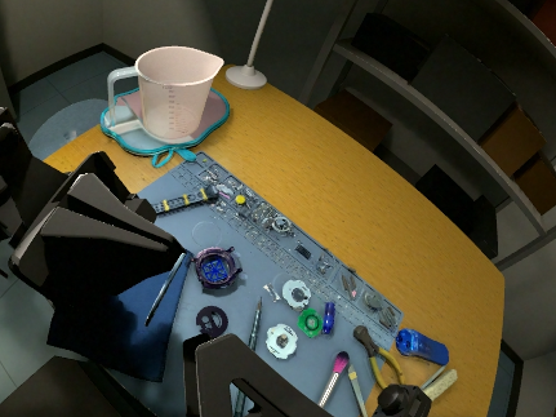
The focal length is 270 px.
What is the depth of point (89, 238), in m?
0.11
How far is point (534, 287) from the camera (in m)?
1.08
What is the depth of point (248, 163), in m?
0.45
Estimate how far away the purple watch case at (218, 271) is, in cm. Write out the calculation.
Physical span ≈ 5.5 cm
Edges: (210, 247), (225, 289)
Apparent span = sqrt((225 - 210)^2 + (289 - 247)^2) = 45 px
Depth = focal length * physical span / apparent span = 270 * 5.5 / 45 = 33.0 cm
